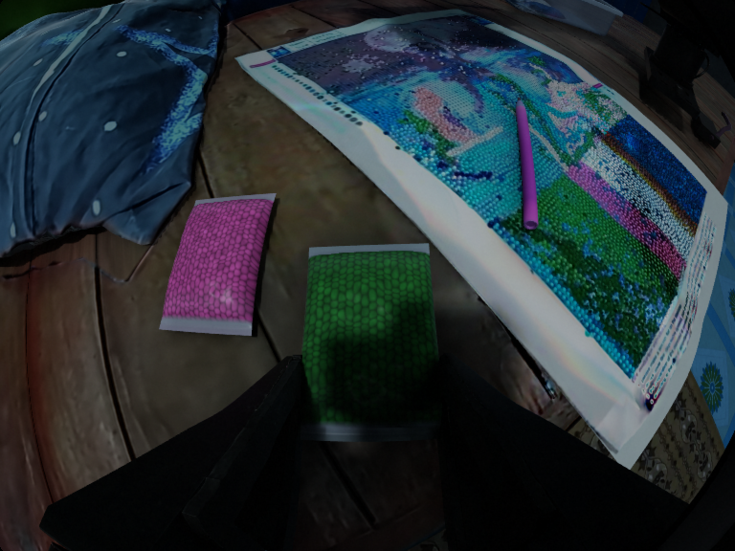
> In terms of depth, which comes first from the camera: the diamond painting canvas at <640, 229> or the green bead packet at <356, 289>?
green bead packet
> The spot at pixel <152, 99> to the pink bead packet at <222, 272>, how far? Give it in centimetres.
15.3
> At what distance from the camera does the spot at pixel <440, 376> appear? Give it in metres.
0.087
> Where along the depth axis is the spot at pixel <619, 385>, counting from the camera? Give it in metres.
0.099
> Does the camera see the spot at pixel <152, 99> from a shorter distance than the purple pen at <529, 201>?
no
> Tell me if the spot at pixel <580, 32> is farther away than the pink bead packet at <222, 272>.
yes
